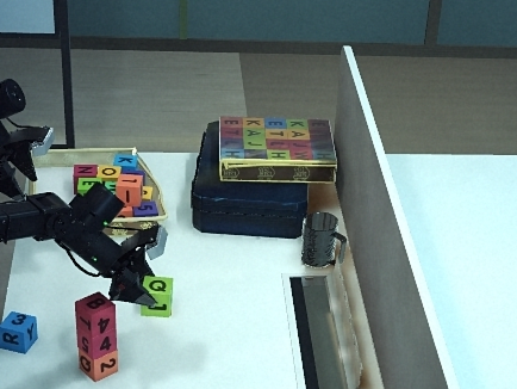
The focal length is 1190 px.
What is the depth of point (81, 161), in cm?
272.6
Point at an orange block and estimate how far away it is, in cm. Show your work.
Location: (132, 191)
Opposite edges: (129, 174), (129, 206)
Apparent span = 206 - 174 = 32 px
True span: about 6.9 cm
Depth = focal length * true span / apparent span = 1190 * 6.9 / 32 = 256.6 cm
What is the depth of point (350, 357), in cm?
223.4
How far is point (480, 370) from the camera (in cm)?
225.7
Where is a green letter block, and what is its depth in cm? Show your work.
Location: (163, 294)
Opposite edges: (155, 316), (158, 276)
Apparent span = sqrt((158 - 155)^2 + (316 - 276)^2) = 40 px
True span: about 6.9 cm
Depth = focal length * true span / apparent span = 1190 * 6.9 / 40 = 205.3 cm
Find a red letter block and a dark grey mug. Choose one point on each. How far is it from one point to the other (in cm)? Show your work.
Red letter block: at (92, 310), depth: about 205.1 cm
Dark grey mug: at (311, 253), depth: about 246.5 cm
Offset across the image: about 36.5 cm
Depth offset = 246.5 - 205.1 = 41.4 cm
Distance = sqrt(offset across the image^2 + depth offset^2) = sqrt(36.5^2 + 41.4^2) = 55.2 cm
